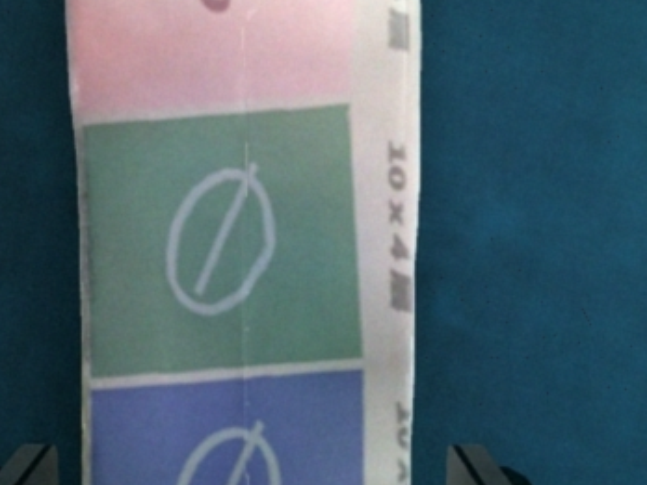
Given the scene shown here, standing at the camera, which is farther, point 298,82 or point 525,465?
point 525,465

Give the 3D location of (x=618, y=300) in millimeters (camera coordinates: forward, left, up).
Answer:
(232, -80, -16)

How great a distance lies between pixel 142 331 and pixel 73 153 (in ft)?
0.217

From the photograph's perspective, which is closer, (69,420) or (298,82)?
(298,82)

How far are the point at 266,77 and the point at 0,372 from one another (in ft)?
0.380

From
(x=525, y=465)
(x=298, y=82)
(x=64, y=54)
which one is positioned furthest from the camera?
(x=525, y=465)

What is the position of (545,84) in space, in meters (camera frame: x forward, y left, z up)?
(0.225, -0.058, 0.042)

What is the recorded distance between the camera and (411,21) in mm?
171

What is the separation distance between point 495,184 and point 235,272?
0.085 metres

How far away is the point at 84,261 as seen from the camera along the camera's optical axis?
17.4 cm

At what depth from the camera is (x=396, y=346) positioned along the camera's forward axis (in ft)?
0.588

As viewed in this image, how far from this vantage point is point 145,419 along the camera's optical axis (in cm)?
17.8

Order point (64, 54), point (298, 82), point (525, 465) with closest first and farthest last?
point (298, 82) < point (64, 54) < point (525, 465)

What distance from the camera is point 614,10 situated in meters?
0.224

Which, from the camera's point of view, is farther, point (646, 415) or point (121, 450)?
point (646, 415)

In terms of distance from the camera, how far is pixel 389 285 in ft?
0.583

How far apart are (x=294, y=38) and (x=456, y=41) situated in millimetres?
67

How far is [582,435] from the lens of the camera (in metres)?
0.235

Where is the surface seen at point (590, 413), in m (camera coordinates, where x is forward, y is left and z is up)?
(0.235, -0.073, -0.047)

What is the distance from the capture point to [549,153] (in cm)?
22.7

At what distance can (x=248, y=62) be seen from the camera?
0.558ft

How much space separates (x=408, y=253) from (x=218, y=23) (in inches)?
2.44

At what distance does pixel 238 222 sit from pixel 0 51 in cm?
9.1
